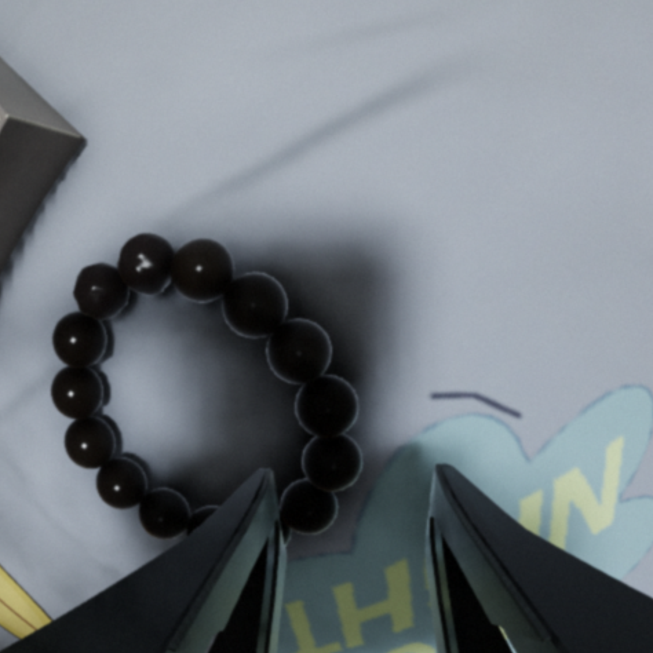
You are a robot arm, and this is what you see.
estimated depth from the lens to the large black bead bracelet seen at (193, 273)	9 cm
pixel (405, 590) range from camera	12 cm
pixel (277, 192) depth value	11 cm
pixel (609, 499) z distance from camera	12 cm
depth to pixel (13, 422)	12 cm
